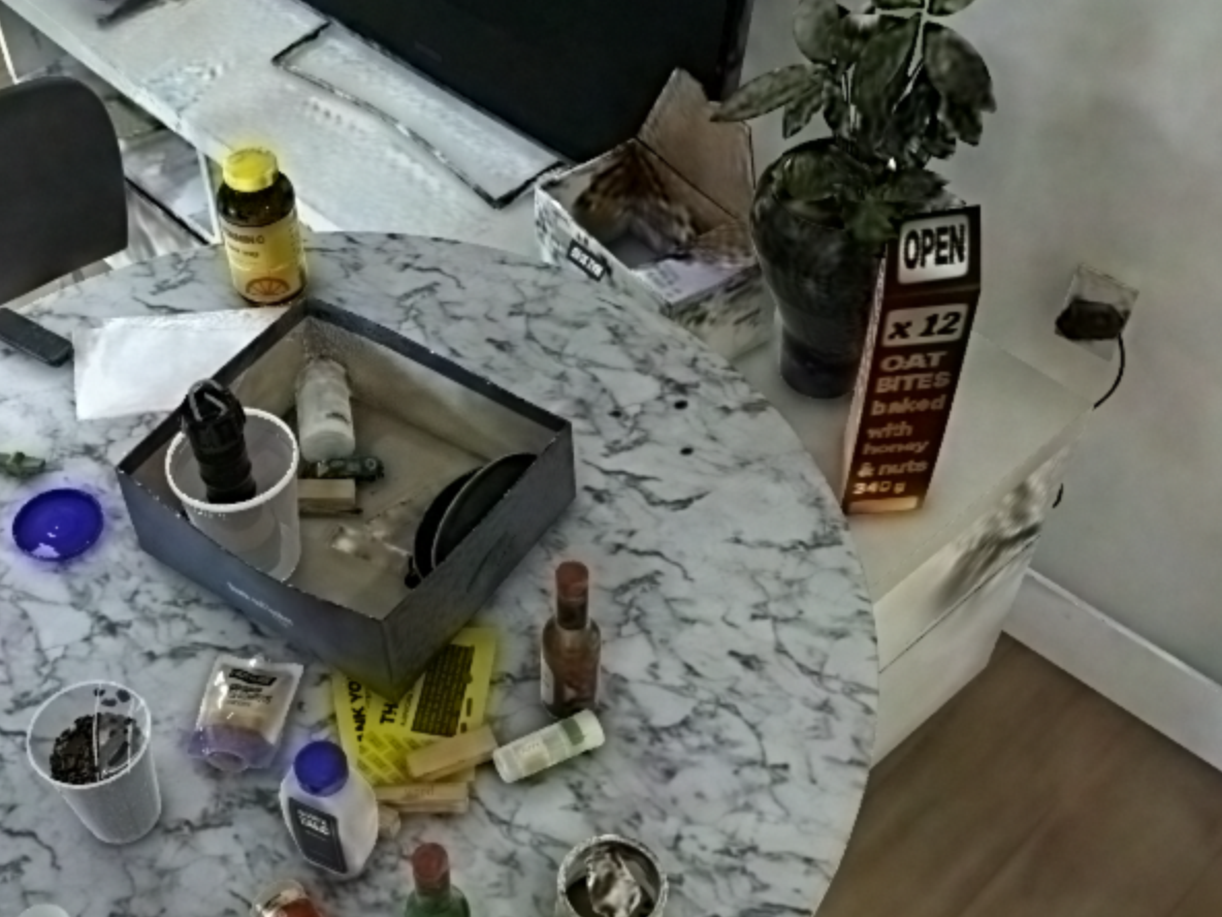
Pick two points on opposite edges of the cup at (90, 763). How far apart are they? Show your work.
True span: about 9.0 cm
Edge pixels: (37, 770), (152, 756)
Apparent span = sqrt((152 - 37)^2 + (770 - 756)^2) = 116 px
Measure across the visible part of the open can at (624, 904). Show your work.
True span: about 7.7 cm
Edge pixels: (557, 893), (662, 911)
Apparent span = sqrt((662 - 557)^2 + (911 - 893)^2) = 107 px
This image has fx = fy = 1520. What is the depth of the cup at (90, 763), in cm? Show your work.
Depth = focal length * true span / apparent span = 1520 * 9.0 / 116 = 117.9 cm
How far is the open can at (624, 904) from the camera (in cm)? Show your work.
Depth = focal length * true span / apparent span = 1520 * 7.7 / 107 = 109.4 cm
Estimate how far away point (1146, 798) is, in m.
2.018
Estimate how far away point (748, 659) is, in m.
1.310
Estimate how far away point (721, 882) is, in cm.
118.3
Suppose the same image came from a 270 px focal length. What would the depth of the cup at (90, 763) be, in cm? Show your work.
Depth = focal length * true span / apparent span = 270 * 9.0 / 116 = 20.9 cm
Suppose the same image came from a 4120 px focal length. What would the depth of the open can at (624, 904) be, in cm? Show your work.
Depth = focal length * true span / apparent span = 4120 * 7.7 / 107 = 296.5 cm
